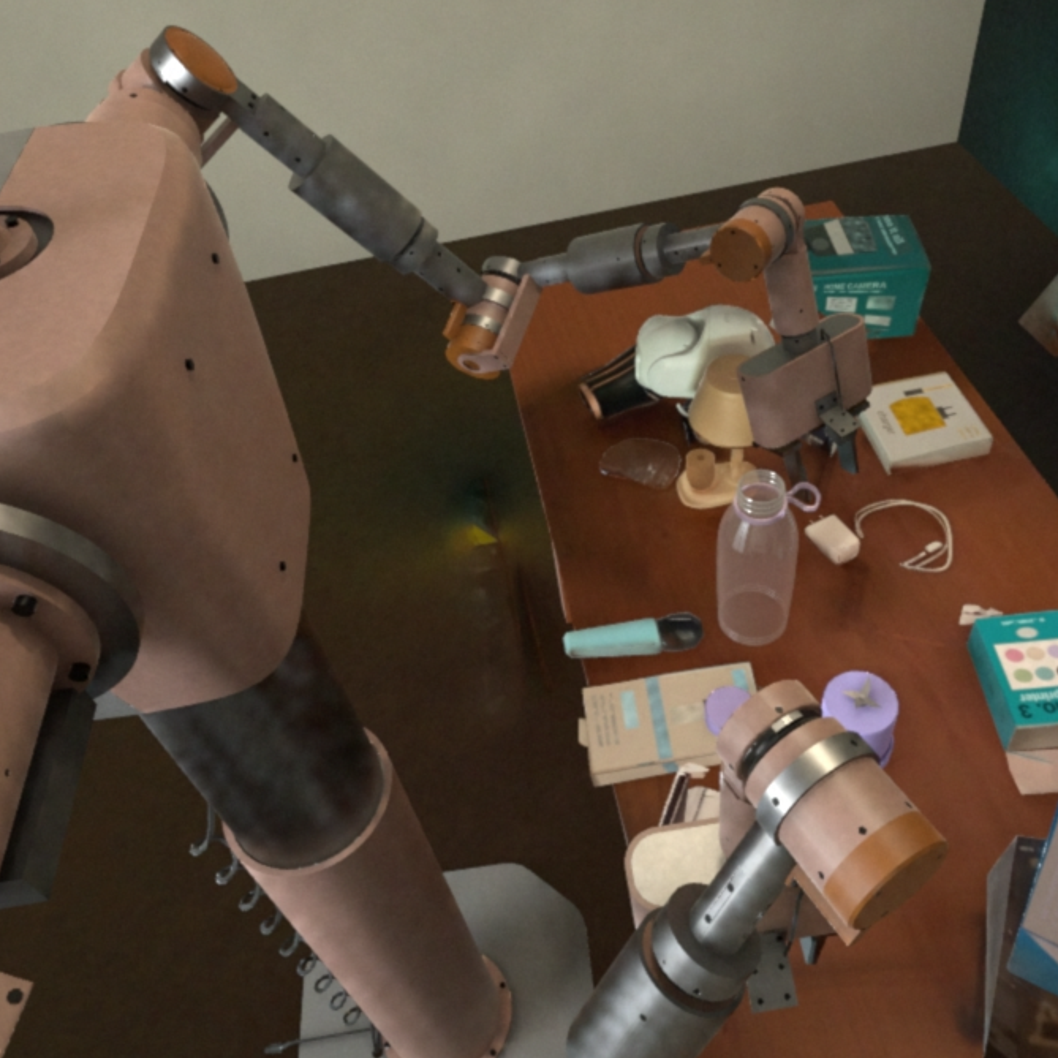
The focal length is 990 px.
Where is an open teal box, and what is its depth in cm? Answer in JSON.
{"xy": [1041, 696], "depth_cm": 93.9}
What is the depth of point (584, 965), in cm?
164.7
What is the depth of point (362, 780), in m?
0.979
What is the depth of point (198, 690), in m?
0.669
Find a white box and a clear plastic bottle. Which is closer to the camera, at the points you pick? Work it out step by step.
White box: pixel (902, 419), depth ≈ 123.9 cm
Clear plastic bottle: pixel (753, 511), depth ≈ 92.5 cm
Compare the depths: 92.5 < 123.9
Closer: clear plastic bottle
